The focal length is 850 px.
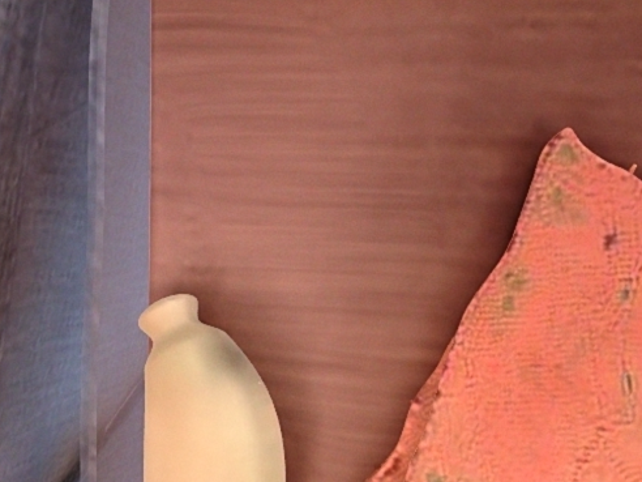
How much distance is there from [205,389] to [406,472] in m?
0.053

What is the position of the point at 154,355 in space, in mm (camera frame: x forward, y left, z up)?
(191, 38, -26)

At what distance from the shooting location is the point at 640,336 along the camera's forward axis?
191 millimetres

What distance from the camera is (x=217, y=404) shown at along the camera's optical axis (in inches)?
7.17

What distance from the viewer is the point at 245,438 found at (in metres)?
0.184

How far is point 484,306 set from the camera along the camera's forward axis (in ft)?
0.642

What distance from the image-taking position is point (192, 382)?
18.3 cm

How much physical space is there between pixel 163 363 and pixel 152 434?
0.62 inches

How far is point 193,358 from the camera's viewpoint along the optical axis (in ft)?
0.611

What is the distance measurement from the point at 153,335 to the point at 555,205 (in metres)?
0.097

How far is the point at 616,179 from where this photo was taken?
0.191 meters

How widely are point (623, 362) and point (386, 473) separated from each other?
0.198 feet

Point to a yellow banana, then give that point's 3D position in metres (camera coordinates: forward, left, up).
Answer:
(218, 460), at (0.180, 0.022, -0.047)

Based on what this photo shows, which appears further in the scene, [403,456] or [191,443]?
[403,456]

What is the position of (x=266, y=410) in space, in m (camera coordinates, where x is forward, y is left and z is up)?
(0.192, 0.012, -0.039)

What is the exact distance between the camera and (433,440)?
0.197 meters
